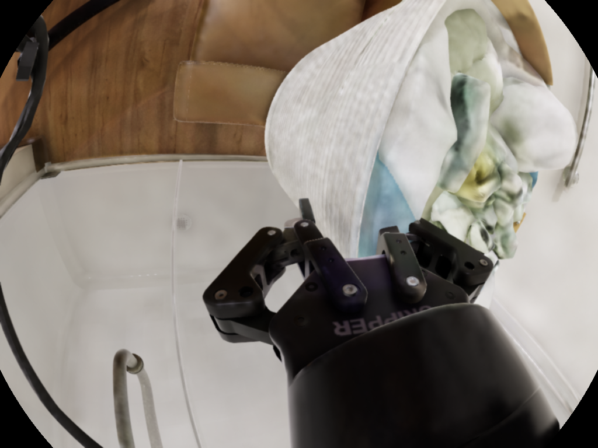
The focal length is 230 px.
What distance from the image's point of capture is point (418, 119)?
0.086 m

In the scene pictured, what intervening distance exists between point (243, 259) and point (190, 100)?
33.1cm

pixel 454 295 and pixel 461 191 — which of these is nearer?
pixel 454 295

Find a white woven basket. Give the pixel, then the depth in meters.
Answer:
(339, 143), 0.142 meters

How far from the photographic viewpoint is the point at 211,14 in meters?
0.379

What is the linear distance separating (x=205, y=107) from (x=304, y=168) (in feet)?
0.731

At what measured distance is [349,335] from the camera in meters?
0.067

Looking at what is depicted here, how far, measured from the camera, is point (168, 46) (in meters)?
0.660

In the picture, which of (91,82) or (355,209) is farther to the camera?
(91,82)

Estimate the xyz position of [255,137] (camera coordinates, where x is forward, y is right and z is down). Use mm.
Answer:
(1083, -218, -433)

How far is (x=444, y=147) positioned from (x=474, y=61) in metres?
0.152

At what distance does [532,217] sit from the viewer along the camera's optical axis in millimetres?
374

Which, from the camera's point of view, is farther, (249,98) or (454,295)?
(249,98)

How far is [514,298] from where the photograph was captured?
41.4 cm

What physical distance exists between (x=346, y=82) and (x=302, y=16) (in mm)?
552

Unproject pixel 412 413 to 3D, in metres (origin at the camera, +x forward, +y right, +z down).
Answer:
(0.026, 0.019, 0.032)

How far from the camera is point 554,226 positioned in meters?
0.314

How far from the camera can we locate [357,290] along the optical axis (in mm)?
76
